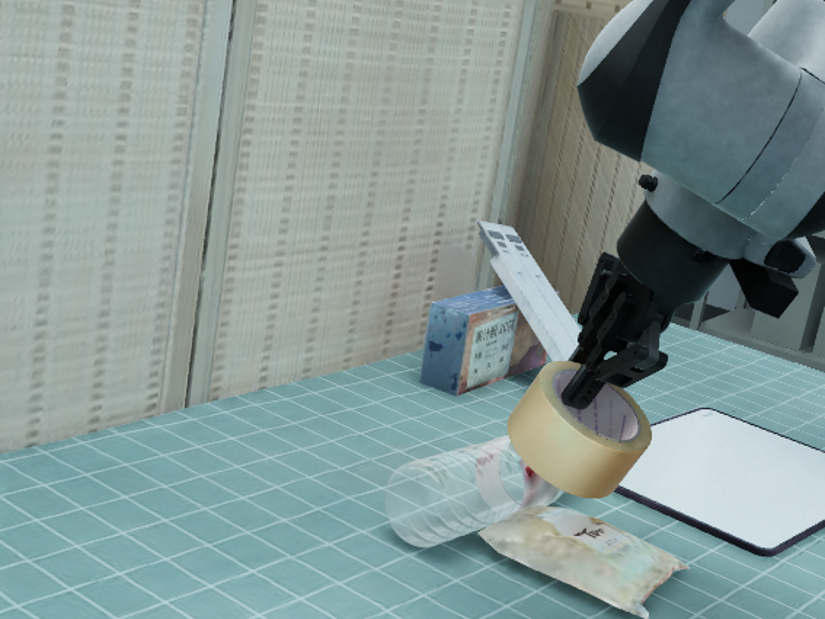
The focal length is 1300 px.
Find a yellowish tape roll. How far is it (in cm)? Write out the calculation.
Position in the image: (616, 433)
Edges: (524, 393), (631, 467)
Size in pixels = √((631 - 524)² + (467 - 393)²) = 130 px
Physical size ≈ 9.5 cm
Distance = focal length × physical size / size in pixels = 1300 × 9.5 / 130 = 95.0 cm
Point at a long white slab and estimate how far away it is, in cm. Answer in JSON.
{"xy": [552, 313], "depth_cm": 139.0}
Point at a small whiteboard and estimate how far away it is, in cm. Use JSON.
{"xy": [752, 474], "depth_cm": 125.1}
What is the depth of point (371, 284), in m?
1.396
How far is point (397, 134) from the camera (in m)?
1.355
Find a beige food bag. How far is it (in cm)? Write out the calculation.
Position in the image: (623, 561)
Edges: (506, 516), (659, 586)
Size in pixels = √((659 - 506)² + (586 - 516)²) = 168 px
Physical size ≈ 12.8 cm
Distance = focal length × physical size / size in pixels = 1300 × 12.8 / 168 = 99.0 cm
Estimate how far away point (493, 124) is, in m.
1.498
